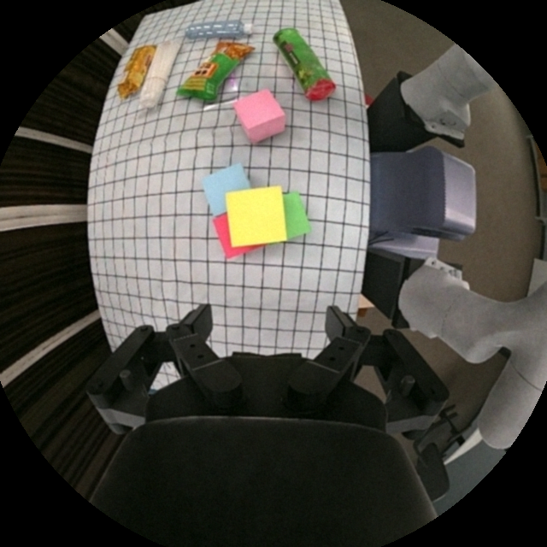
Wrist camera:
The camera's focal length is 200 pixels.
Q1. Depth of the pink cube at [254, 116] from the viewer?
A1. around 26.8 centimetres

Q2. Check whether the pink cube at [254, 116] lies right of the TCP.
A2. no

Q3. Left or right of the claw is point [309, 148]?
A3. right

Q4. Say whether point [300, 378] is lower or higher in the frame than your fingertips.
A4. lower

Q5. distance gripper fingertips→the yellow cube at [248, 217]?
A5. around 14.0 centimetres

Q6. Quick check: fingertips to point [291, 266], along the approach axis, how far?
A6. around 25.2 centimetres

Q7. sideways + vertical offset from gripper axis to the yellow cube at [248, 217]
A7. left by 2.7 centimetres; up by 7.8 centimetres

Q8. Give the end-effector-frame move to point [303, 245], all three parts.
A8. right by 6.4 centimetres; up by 3.1 centimetres; forward by 25.0 centimetres

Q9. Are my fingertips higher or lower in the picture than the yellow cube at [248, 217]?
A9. lower

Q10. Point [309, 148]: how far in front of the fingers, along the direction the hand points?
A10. around 24.5 centimetres

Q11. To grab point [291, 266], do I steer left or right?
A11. right

